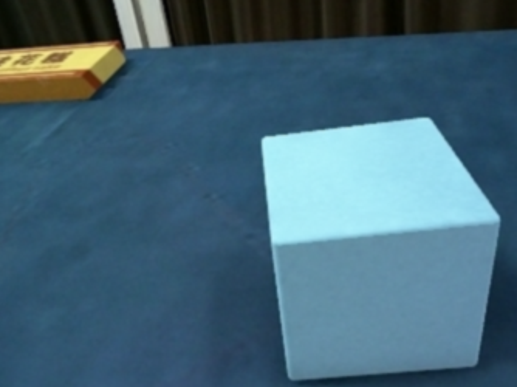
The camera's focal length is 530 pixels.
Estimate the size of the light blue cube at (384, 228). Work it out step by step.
Real size ≈ 6.8 cm
Edges: (374, 123), (399, 371)
Size in the image = √((399 - 374)² + (371 - 123)²) = 249 px
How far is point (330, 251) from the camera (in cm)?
12.0
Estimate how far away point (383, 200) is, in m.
0.126
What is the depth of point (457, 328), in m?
0.133
